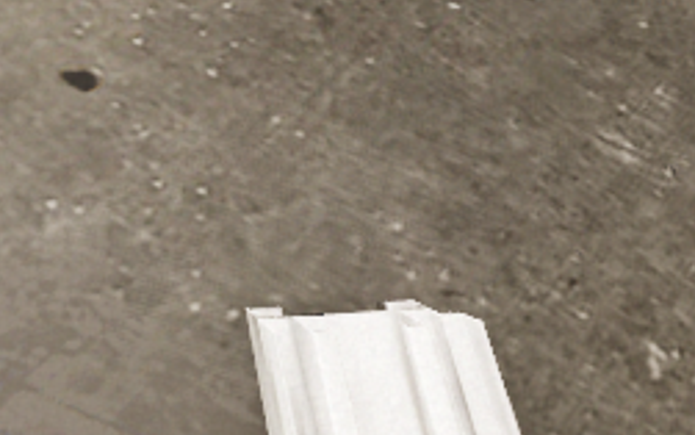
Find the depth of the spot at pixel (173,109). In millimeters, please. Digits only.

479

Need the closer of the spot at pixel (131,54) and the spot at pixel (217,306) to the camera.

spot at pixel (217,306)

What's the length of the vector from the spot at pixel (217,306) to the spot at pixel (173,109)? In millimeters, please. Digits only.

104

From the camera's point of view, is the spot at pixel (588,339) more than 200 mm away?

yes

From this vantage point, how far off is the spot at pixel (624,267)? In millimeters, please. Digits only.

468

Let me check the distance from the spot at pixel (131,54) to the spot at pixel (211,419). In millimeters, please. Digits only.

188

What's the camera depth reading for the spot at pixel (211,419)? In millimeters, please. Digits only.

385

